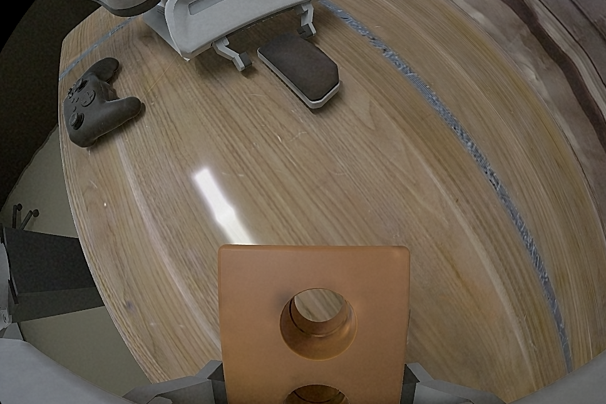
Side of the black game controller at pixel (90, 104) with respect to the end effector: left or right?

left

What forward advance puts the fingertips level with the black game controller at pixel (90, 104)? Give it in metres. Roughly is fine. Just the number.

0.09

